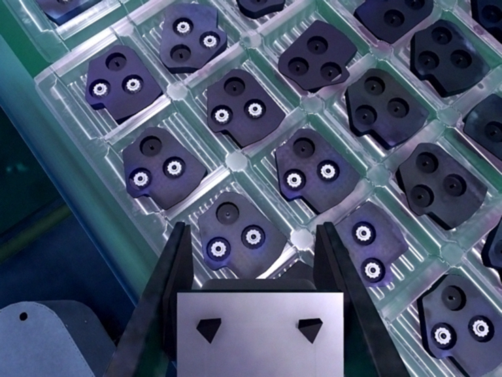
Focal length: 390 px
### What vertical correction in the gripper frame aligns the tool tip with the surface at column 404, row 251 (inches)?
Down 0.6 in.

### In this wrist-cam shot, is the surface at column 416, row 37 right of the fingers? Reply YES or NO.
YES.

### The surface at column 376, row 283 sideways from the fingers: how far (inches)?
Right 2.5 in.

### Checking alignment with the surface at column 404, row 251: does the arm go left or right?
Right.

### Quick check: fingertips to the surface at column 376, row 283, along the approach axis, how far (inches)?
About 0.6 in.

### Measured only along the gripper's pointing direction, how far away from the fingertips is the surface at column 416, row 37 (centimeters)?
About 10.8 cm.

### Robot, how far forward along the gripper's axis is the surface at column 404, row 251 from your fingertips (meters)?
About 0.025 m.

